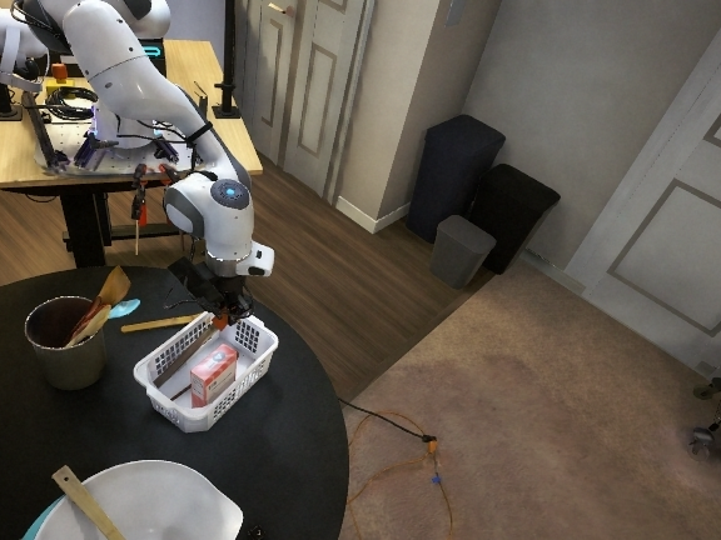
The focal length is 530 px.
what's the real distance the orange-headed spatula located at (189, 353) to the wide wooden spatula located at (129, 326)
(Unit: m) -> 0.25
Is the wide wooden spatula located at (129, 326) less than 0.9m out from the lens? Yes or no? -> No
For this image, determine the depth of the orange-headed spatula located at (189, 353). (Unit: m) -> 1.15
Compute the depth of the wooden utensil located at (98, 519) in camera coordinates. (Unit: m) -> 0.87
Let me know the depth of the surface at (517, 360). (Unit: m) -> 2.55
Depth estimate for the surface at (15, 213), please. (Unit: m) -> 2.57
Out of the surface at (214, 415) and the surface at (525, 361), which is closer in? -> surface at (214, 415)
